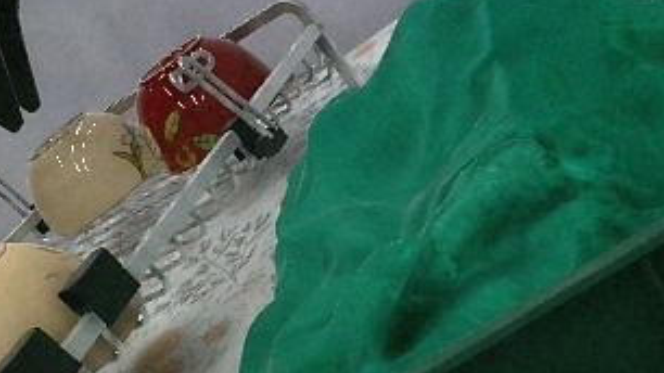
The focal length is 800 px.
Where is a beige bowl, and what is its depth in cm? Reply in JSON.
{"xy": [94, 181], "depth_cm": 63.3}
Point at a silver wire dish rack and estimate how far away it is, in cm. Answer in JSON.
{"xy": [103, 302], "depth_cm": 37.6}
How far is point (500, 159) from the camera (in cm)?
26.2
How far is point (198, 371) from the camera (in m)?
0.434
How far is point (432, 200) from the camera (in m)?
0.284
